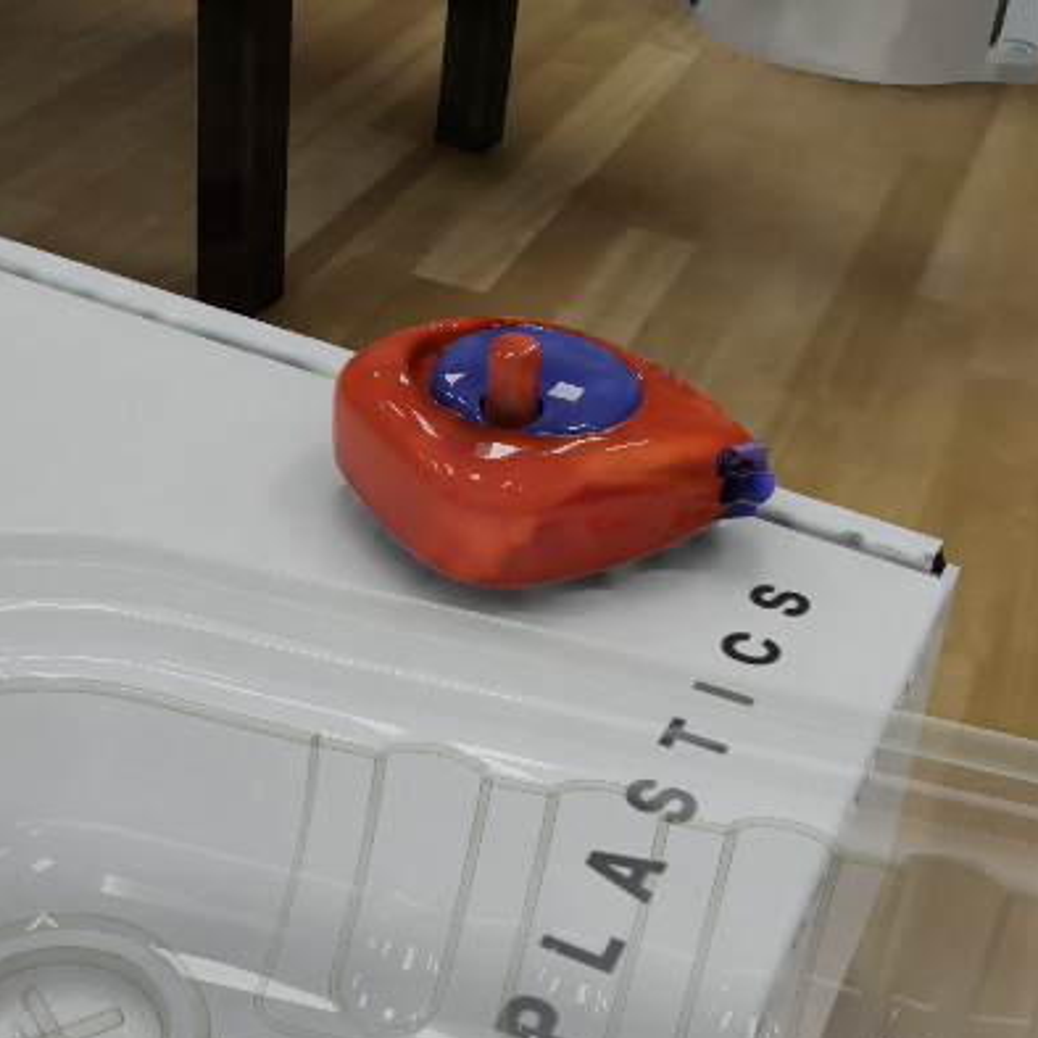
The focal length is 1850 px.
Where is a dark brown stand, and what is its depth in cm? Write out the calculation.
Pixel: (243, 27)
Edges: (198, 159), (287, 159)
Apparent size = 287 - 198 = 89 px
Actual size ≈ 2.6 cm
Depth = focal length · actual size / apparent size = 1850 · 2.6 / 89 = 54.0 cm
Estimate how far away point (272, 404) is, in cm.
33.9
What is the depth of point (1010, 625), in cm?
51.0
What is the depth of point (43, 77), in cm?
70.9
